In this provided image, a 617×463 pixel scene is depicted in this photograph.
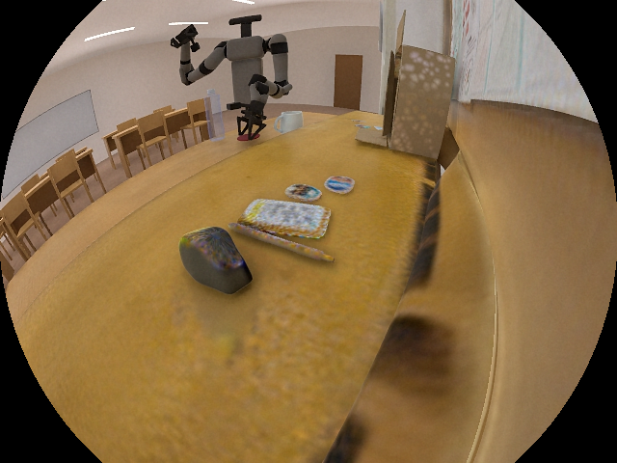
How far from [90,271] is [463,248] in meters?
0.487

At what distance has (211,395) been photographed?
4.75 inches

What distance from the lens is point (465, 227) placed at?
189 millimetres

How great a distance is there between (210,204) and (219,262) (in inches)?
6.90

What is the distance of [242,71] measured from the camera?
2.916 ft

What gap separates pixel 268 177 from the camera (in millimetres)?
395

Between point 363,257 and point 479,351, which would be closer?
point 479,351

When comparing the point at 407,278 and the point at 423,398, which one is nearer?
the point at 423,398

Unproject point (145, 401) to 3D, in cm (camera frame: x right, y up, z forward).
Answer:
(-14.0, -14.5, 10.1)

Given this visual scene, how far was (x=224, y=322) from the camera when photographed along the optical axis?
0.571 ft

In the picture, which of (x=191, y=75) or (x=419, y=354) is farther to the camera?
(x=191, y=75)

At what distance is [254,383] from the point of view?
0.438 ft

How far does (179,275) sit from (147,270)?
0.178ft

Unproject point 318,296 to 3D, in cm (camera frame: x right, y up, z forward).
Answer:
(1.0, -6.3, 19.9)

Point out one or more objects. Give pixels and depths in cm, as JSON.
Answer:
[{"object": "white card", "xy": [302, 225], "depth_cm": 27.7}, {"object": "white mug", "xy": [286, 118], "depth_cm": 70.8}, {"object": "sticker", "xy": [315, 194], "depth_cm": 33.9}, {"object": "brown cardboard box", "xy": [414, 124], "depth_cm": 47.0}, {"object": "pen", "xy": [280, 241], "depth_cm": 24.3}, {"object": "translucent water bottle", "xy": [211, 103], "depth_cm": 69.8}]

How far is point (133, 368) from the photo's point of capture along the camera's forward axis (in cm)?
12.1

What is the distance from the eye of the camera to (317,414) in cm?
11.6

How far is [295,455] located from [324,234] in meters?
0.234
